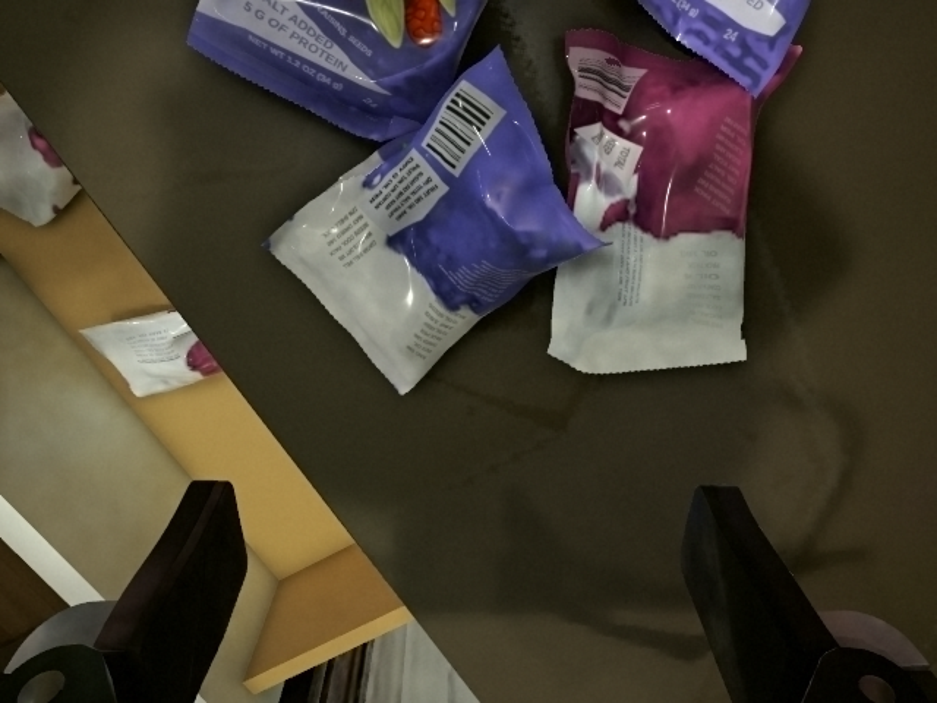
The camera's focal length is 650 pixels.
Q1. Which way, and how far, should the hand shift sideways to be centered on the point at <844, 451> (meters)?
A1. That's 0.160 meters right.

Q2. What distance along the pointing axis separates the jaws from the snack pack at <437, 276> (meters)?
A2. Still 0.104 meters.

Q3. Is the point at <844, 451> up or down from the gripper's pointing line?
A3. In the gripper's frame, the vertical direction toward the point at <844, 451> is down.

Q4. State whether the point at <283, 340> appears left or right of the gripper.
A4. Easy: left.

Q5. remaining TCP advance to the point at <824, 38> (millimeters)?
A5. Looks like 133 millimeters.

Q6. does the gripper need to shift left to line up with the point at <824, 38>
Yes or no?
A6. No

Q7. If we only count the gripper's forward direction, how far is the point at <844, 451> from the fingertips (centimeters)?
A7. The point at <844, 451>: 12.2 centimeters.

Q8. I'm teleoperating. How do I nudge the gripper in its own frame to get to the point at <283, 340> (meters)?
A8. Move 0.071 meters left, 0.024 meters down and 0.120 meters forward.

